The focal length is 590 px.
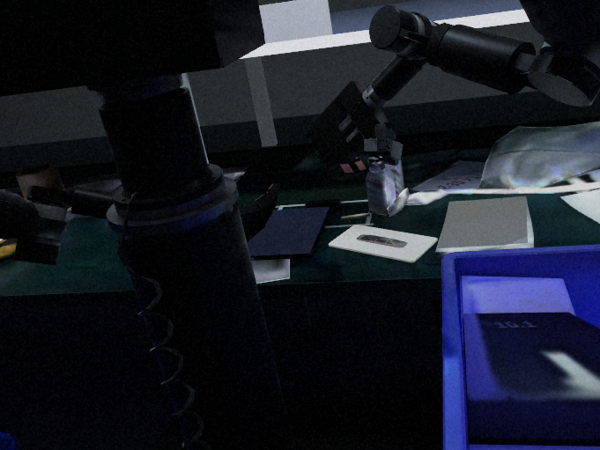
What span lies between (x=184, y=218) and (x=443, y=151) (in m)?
1.08

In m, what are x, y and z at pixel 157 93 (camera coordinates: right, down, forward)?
(-0.170, -0.157, 0.717)

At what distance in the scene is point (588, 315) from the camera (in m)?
0.71

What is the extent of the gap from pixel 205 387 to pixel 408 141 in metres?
1.16

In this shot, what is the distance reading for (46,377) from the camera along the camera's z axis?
2287 millimetres

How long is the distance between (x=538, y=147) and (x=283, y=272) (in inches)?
27.02

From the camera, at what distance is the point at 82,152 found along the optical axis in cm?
230.2

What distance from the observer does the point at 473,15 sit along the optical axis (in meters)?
1.17

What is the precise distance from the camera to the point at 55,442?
193.7cm

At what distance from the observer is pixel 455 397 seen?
497 millimetres

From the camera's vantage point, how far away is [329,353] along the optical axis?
6.878 feet

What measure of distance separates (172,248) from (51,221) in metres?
0.39

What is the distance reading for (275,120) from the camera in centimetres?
227.8

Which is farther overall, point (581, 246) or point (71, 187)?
point (71, 187)

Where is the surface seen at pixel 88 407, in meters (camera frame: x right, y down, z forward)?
(-0.724, 0.628, 2.072)

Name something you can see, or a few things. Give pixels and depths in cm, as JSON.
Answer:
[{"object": "dark panel", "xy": [542, 367], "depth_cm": 53.3}, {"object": "flat rectangular slab", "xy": [475, 228], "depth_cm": 110.5}]
